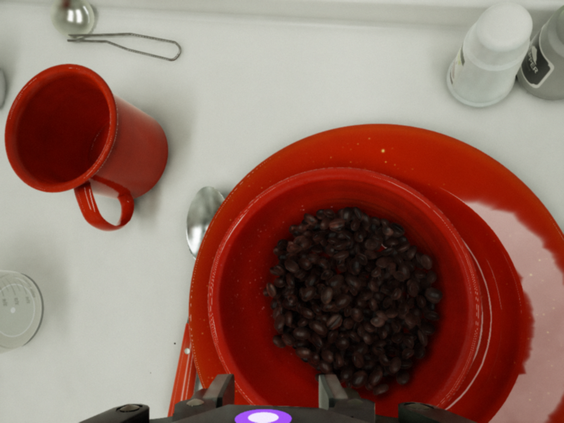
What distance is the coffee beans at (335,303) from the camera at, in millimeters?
287 mm
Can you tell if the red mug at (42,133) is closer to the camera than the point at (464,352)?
no
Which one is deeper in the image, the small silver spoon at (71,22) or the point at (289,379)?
the small silver spoon at (71,22)
